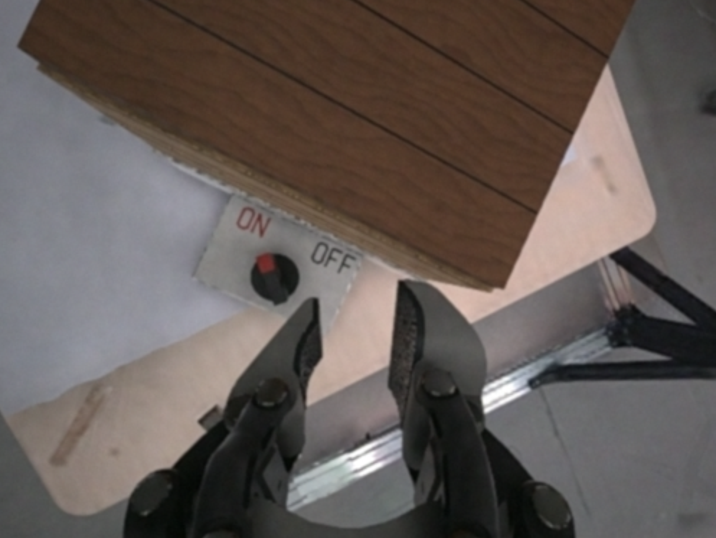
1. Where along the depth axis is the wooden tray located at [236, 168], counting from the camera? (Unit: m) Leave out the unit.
0.116
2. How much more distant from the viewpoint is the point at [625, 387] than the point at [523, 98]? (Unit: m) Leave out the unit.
0.929
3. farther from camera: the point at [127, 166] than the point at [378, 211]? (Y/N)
Y
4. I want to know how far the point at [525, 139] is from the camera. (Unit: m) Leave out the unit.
0.121
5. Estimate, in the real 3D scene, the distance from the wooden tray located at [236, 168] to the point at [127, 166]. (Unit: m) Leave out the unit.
0.168
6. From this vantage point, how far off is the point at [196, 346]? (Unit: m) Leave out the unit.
0.256
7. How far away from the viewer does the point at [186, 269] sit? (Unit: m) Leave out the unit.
0.234
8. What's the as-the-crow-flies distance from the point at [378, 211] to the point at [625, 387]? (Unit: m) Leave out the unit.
1.366
